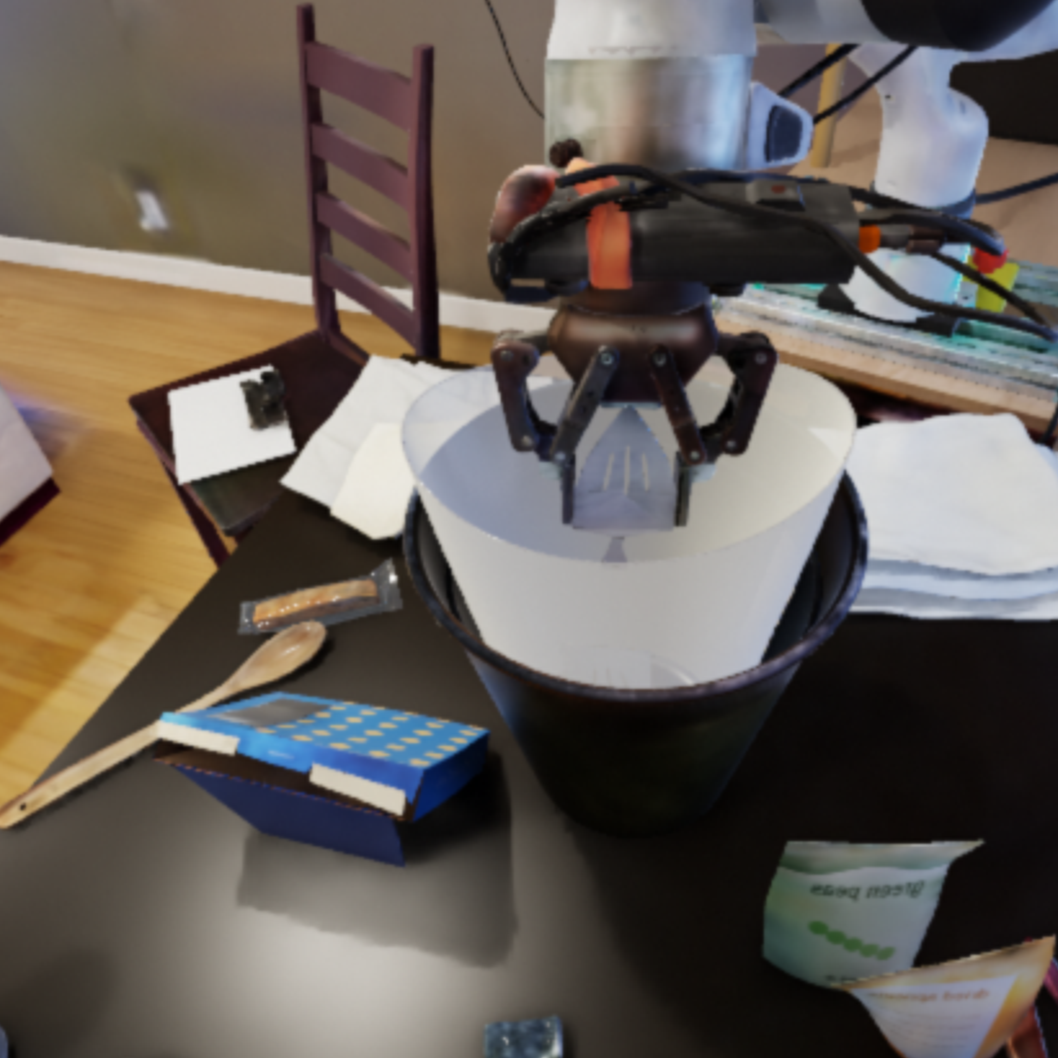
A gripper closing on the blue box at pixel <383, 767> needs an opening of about 10.9 cm.
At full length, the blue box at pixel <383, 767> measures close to 20.7 cm.
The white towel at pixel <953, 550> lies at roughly 80.8 cm from the camera.
